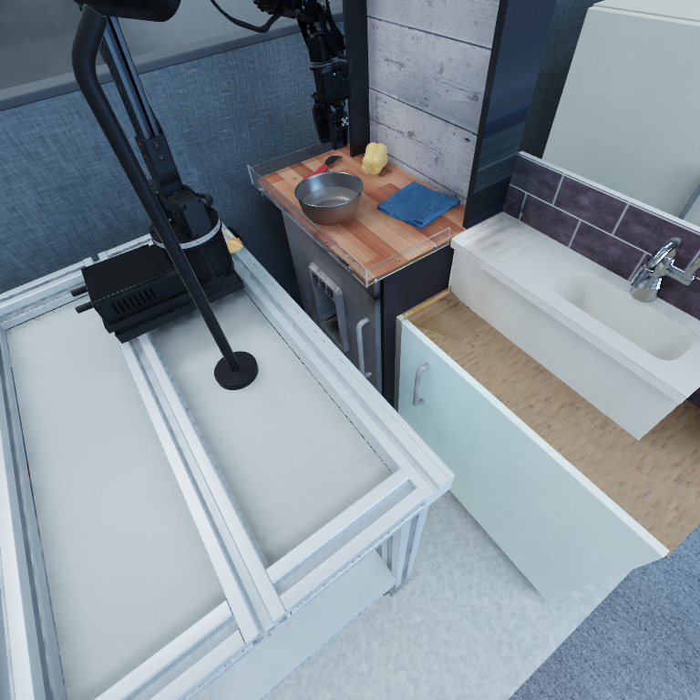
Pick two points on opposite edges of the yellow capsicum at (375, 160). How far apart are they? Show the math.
Real size ≈ 6.1 cm
Opposite edges: (372, 174), (379, 143)
Size in the image = √((379 − 372)² + (174 − 143)²) = 32 px
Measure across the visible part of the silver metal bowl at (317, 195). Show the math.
Real size ≈ 10.7 cm
Opposite edges: (297, 198), (360, 198)
Size in the image = 360 − 297 = 63 px
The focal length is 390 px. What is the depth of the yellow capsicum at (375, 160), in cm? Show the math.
Depth = focal length × real size ÷ size in the image = 390 × 6.1 ÷ 32 = 74.3 cm
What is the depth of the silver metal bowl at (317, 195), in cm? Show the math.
Depth = focal length × real size ÷ size in the image = 390 × 10.7 ÷ 63 = 66.2 cm
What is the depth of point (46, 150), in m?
0.647
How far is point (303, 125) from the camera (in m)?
0.861
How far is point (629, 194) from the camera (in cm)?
98.1
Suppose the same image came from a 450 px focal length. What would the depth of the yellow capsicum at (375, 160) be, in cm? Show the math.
Depth = focal length × real size ÷ size in the image = 450 × 6.1 ÷ 32 = 85.8 cm
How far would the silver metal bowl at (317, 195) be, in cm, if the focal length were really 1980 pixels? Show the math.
Depth = focal length × real size ÷ size in the image = 1980 × 10.7 ÷ 63 = 336.3 cm
